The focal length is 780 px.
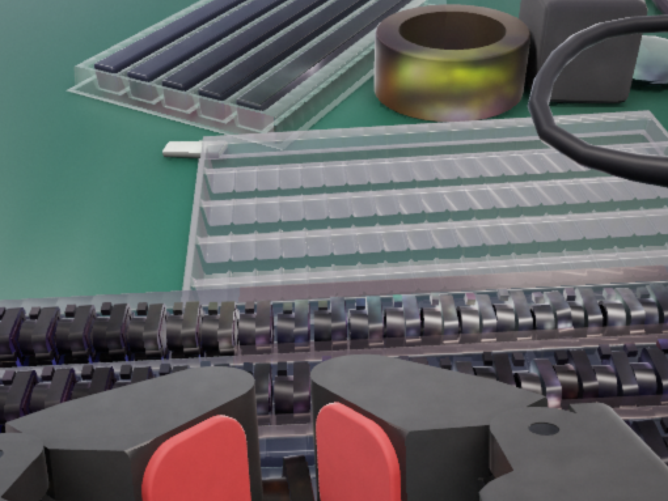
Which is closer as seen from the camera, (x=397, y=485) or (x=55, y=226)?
(x=397, y=485)

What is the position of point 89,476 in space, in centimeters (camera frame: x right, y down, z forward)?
(-5.0, 4.7, 15.9)

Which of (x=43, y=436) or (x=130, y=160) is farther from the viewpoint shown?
(x=130, y=160)

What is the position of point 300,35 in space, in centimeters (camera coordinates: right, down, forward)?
(-2.8, -18.0, 65.6)

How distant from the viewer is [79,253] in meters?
0.463

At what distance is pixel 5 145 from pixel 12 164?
0.030m

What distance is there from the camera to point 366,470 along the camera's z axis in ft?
0.559

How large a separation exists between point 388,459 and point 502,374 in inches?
4.80

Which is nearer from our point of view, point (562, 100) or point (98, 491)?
point (98, 491)

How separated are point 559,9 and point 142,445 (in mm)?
486

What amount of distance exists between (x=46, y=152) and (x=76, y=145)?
0.022m

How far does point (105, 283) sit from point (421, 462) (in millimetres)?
316

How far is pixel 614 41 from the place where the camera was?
1.836 ft

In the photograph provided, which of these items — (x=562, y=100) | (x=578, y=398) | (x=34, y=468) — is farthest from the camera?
(x=562, y=100)

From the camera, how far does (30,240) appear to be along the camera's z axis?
0.475 m

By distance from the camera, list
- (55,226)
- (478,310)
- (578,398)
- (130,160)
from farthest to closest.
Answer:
(130,160), (55,226), (478,310), (578,398)

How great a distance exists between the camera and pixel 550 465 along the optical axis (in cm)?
14.1

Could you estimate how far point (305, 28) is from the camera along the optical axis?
0.669 m

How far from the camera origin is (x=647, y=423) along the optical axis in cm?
25.2

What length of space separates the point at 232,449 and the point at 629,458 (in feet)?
0.280

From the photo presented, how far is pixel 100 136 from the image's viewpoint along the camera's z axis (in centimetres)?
57.7

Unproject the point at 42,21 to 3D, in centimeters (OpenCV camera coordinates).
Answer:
(-28.8, -22.6, 76.8)

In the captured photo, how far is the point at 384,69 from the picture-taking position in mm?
584
